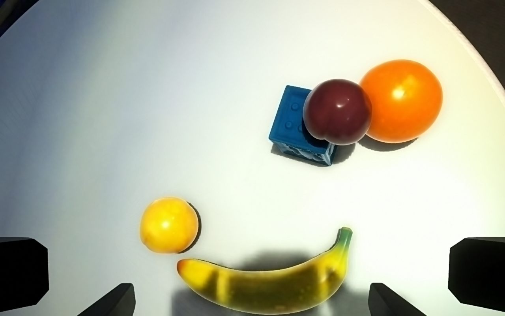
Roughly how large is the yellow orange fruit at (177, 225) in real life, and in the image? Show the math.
Actual size: about 5.8 cm
Opposite edges: (140, 225), (198, 225)
Size in the image = 198 - 140 = 58 px
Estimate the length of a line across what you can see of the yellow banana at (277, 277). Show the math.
Actual size: about 14.5 cm
Opposite edges: (197, 294), (347, 263)
Size in the image = sqrt((347 - 197)^2 + (294 - 263)^2) = 153 px
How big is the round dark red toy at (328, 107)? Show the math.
Actual size: about 5.2 cm
Opposite edges: (305, 100), (371, 121)
Size in the image = sqrt((371 - 305)^2 + (121 - 100)^2) = 69 px
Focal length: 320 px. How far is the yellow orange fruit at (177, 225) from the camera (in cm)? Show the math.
Depth = focal length * actual size / size in the image = 320 * 5.8 / 58 = 32.0 cm
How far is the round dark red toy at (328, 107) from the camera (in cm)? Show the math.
Depth = focal length * actual size / size in the image = 320 * 5.2 / 69 = 24.1 cm
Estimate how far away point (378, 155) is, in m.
0.307
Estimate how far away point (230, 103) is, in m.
0.377
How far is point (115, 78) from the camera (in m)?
0.452
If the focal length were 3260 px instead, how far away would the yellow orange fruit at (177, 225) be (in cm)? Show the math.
Depth = focal length * actual size / size in the image = 3260 * 5.8 / 58 = 326.0 cm
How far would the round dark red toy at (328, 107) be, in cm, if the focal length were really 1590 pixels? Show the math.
Depth = focal length * actual size / size in the image = 1590 * 5.2 / 69 = 119.8 cm
